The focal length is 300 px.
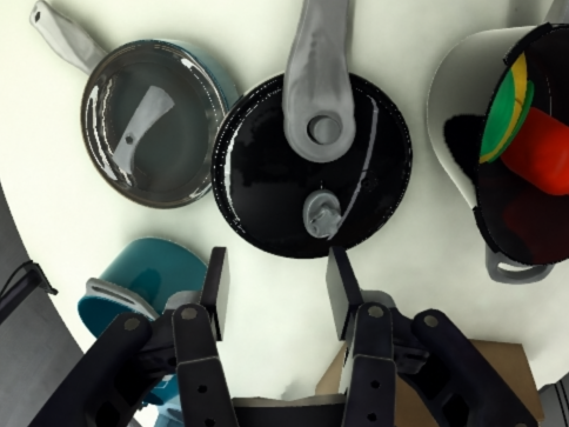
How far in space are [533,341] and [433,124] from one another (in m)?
0.334

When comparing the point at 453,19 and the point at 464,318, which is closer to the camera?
the point at 453,19

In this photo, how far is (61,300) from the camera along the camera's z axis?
364 mm

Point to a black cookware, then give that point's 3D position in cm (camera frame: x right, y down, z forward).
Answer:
(320, 162), at (1.9, -2.7, 15.6)

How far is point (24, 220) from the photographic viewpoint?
27.9 centimetres

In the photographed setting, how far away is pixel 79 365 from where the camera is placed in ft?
0.199

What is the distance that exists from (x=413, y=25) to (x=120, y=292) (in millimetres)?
243

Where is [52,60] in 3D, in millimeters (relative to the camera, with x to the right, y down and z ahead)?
(-190, -133, 169)

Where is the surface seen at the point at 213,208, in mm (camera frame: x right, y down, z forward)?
(-55, -4, 225)

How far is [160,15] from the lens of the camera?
0.151 m

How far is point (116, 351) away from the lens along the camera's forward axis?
0.222 ft

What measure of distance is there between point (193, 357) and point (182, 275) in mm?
164

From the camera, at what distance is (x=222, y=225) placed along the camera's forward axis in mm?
232

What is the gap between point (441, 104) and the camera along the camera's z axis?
12.8 centimetres

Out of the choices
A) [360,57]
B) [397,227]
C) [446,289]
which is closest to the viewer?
[360,57]

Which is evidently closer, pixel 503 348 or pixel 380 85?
pixel 380 85

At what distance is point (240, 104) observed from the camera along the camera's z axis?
0.458 ft

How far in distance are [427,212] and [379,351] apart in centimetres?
15.1

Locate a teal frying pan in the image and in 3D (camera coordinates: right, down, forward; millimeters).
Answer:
(75, 42), at (-138, -119, 142)
